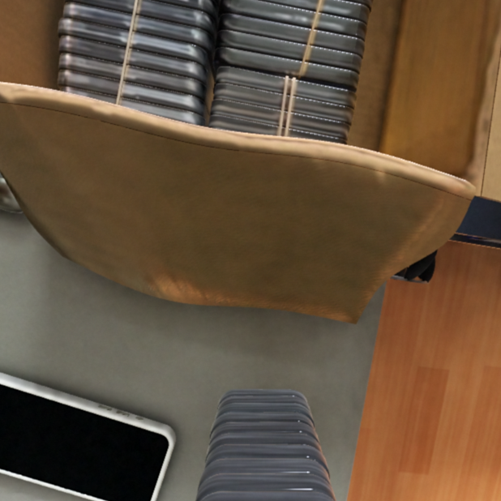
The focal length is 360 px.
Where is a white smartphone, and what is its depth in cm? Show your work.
Pixel: (2, 404)
Opposite edges: (49, 487), (76, 396)
Apparent size = √((76 - 49)² + (487 - 396)²) = 95 px
Real size ≈ 8.1 cm
Depth = focal length × real size / apparent size = 360 × 8.1 / 95 = 30.7 cm
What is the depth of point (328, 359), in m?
0.293
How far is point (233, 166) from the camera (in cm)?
15.5
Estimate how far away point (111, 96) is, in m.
0.208
